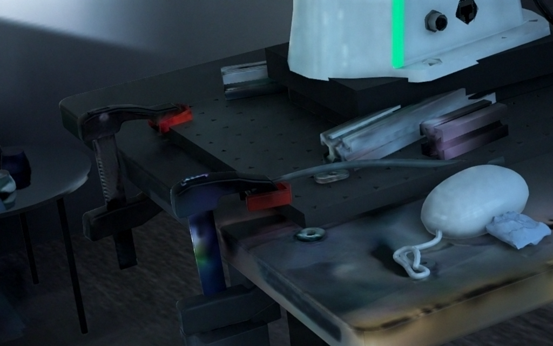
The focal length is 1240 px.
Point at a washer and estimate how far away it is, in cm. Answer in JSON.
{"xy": [306, 231], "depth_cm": 85.7}
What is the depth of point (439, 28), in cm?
98.6
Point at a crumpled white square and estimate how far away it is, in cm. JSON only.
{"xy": [531, 230], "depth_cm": 80.0}
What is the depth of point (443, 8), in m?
0.993
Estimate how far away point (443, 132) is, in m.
0.913
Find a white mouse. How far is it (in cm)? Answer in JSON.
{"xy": [448, 215], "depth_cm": 81.7}
